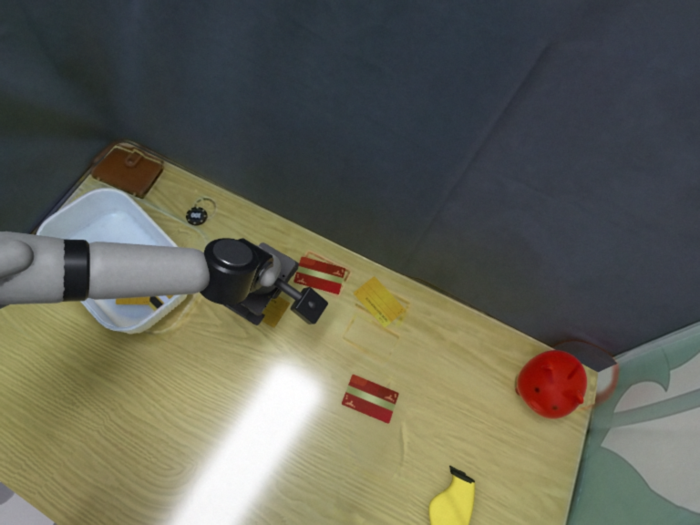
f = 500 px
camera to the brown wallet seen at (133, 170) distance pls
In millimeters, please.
938
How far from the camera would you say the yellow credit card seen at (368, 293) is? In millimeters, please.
916
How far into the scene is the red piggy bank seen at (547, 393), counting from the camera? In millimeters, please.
797
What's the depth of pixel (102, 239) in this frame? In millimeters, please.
888
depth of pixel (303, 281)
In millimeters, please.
908
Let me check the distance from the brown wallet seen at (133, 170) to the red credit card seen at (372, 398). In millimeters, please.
612
